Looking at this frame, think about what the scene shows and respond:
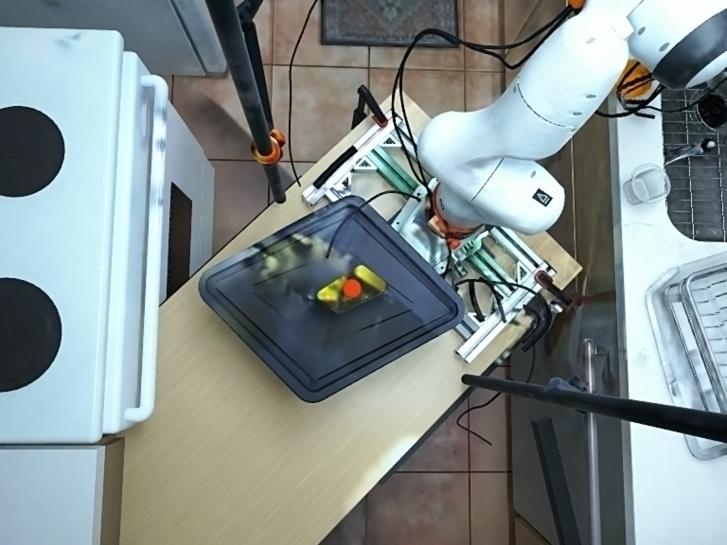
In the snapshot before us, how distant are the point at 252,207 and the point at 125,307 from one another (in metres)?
0.940

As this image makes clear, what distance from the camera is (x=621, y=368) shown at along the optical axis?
1130 millimetres

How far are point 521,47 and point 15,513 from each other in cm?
175.8

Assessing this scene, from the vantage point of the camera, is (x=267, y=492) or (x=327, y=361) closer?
(x=327, y=361)

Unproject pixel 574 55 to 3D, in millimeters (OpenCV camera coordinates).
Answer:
(245, -252, 688)

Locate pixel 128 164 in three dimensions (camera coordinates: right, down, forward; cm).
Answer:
(-45.6, -21.0, 114.8)

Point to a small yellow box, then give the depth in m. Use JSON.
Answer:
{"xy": [342, 300], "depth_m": 1.038}

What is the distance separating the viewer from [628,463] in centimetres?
110.1

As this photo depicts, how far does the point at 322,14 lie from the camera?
82.83 inches

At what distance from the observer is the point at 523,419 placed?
69.16 inches

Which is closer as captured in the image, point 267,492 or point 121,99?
point 121,99

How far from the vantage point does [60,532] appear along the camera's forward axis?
1023 mm

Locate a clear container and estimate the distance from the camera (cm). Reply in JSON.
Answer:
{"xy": [655, 186], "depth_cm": 112.1}

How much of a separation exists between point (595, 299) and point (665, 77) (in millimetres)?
725

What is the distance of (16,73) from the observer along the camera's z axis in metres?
1.091

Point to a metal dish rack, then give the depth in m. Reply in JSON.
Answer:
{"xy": [712, 271], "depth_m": 1.003}

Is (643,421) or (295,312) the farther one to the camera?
(295,312)

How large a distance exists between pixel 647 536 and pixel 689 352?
345 mm

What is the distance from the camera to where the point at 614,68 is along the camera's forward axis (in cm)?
69.2

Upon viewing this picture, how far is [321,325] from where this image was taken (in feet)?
3.573
